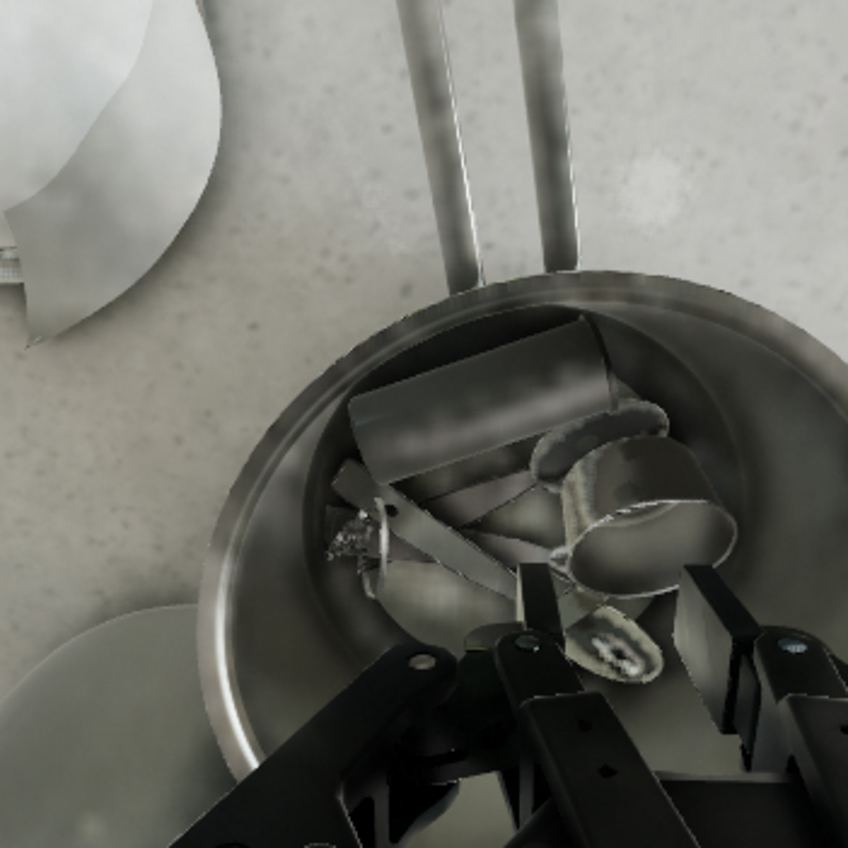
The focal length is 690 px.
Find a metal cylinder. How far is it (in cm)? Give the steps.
Position in the image: (535, 402)
Edges: (360, 450), (608, 359)
Size in the image = √((608 - 360)² + (450 - 359)²) = 264 px
True size ≈ 8.1 cm
Depth = focal length × true size / size in the image = 690 × 8.1 / 264 = 21.2 cm
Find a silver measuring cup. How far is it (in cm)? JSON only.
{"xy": [680, 520], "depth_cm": 24.6}
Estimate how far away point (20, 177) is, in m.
0.17
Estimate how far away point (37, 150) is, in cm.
16.2
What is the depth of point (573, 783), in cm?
8.1
